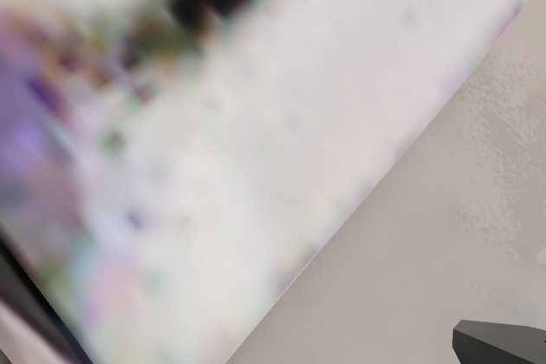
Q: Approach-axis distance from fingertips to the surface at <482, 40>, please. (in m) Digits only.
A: 0.109
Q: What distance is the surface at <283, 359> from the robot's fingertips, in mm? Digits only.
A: 106
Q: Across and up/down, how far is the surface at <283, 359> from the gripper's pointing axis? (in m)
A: right by 0.020, down by 0.053
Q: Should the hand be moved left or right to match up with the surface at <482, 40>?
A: right
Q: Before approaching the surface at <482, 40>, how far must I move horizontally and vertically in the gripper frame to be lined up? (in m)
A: right by 0.078, up by 0.042
